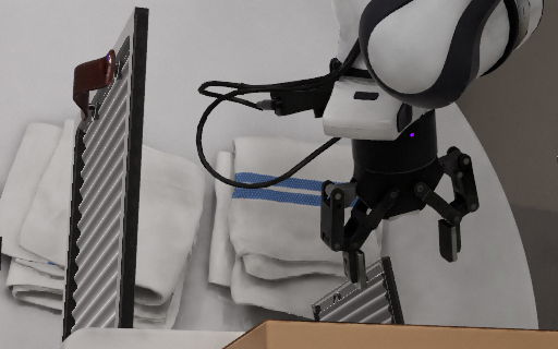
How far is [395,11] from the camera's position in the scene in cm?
141.2

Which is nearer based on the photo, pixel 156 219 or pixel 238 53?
pixel 156 219

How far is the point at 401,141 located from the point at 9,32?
1.507ft

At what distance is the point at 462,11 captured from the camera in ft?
4.553

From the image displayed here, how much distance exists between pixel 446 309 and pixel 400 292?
0.051 m

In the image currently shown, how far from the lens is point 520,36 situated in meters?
1.491

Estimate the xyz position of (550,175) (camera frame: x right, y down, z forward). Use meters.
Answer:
(0.413, 0.001, 2.795)

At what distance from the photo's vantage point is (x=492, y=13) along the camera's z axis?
55.11 inches

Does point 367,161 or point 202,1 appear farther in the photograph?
point 202,1

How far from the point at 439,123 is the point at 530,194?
0.872 meters

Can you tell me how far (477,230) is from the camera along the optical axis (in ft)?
6.279

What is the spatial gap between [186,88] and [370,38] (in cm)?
46.1

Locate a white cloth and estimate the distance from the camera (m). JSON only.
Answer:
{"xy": [43, 288], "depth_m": 1.740}

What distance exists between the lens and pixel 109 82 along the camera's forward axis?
1.070 meters

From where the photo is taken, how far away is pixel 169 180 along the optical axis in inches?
69.94

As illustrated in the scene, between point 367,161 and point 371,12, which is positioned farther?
point 367,161

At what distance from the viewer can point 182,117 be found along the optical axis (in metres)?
1.851

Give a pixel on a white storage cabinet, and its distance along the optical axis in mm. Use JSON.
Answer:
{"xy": [88, 291], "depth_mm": 1103}

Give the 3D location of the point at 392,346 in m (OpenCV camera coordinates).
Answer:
(0.054, 0.081, 0.866)
